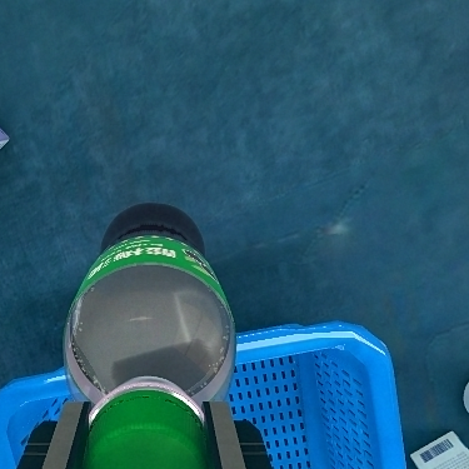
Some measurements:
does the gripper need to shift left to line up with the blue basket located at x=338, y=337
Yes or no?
No

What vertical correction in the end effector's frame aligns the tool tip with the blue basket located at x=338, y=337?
Down 0.056 metres

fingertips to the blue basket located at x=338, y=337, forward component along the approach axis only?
0.211 metres

